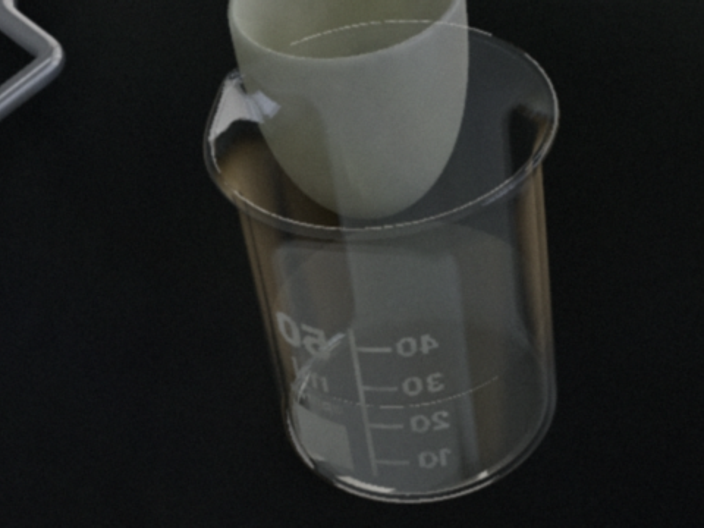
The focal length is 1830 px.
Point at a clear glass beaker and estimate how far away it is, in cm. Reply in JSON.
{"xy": [383, 170], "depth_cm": 30.1}
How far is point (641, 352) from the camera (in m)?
0.309
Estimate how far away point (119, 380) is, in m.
0.321
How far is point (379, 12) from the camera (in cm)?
34.8
